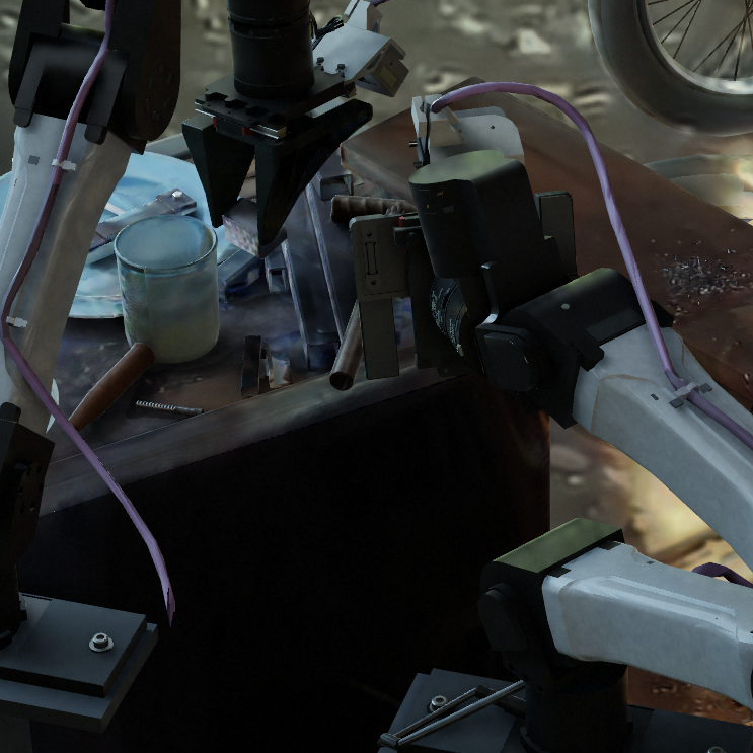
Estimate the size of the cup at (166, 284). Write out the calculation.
True size ≈ 10.6 cm
Edge pixels: (165, 214), (168, 363)
Size in the image = √((168 − 165)² + (363 − 214)²) = 149 px
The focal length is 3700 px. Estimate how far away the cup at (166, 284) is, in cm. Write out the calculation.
Depth = focal length × true size / size in the image = 3700 × 10.6 / 149 = 263.2 cm
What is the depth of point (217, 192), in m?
2.629
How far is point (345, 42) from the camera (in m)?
2.648
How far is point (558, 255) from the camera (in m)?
2.123
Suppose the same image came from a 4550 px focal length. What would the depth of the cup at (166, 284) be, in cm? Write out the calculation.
Depth = focal length × true size / size in the image = 4550 × 10.6 / 149 = 323.7 cm
